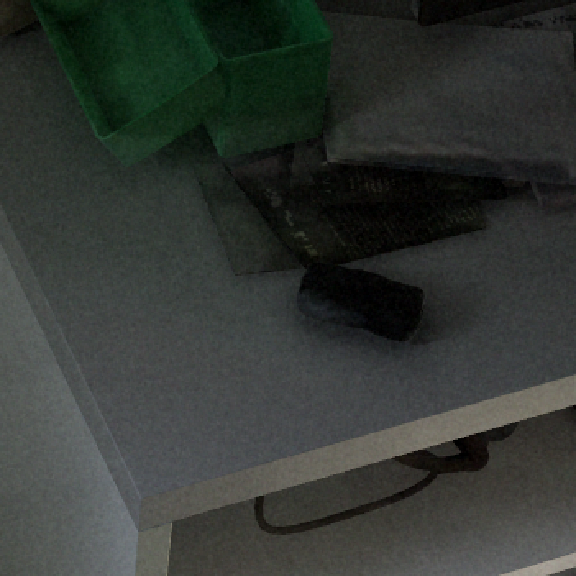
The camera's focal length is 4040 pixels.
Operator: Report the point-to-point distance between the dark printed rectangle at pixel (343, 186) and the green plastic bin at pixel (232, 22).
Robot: approx. 0.5 feet
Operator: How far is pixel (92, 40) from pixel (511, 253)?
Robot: approx. 1.0 feet
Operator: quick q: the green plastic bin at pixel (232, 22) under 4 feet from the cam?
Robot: no
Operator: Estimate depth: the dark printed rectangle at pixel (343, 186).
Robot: approx. 7.9 feet
